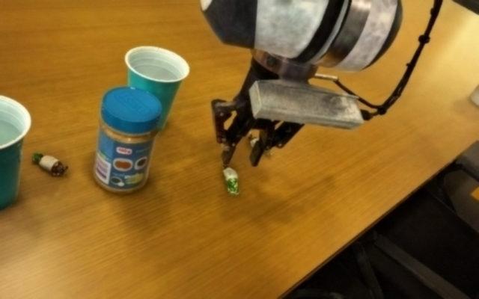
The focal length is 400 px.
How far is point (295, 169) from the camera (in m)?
0.703
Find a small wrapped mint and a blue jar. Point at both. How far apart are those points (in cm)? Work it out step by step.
Small wrapped mint: at (48, 163), depth ~ 52.8 cm
Blue jar: at (112, 152), depth ~ 49.5 cm
Gap in the image plane ~ 9.8 cm
Depth gap = 52.8 - 49.5 = 3.3 cm
Total distance = sqrt(gap in the image plane**2 + depth gap**2) = sqrt(9.8**2 + 3.3**2) = 10.3 cm
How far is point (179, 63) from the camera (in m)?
0.633
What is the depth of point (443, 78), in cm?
128.1
